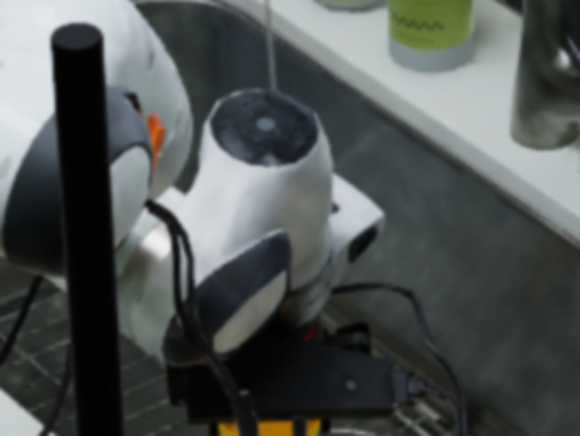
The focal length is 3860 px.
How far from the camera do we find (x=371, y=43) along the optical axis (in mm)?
2818

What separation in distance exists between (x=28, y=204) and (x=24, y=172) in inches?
0.67

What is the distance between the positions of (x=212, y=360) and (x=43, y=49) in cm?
22.0

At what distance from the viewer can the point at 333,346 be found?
263.8 centimetres

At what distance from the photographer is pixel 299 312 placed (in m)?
2.54

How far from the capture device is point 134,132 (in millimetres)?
2054

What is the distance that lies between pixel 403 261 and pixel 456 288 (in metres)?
0.06

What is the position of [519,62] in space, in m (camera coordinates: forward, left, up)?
(2.680, -0.159, 0.108)

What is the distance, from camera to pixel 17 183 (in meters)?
2.02

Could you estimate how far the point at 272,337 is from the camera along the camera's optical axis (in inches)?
100.57

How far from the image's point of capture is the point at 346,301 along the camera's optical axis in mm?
2900

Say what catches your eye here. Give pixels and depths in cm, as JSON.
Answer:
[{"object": "sink grid", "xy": [445, 432], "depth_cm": 279.1}]

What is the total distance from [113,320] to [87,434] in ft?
0.19

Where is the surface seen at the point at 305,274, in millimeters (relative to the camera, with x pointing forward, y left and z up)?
(2517, -10, -37)

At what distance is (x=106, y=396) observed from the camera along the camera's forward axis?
161.5 cm
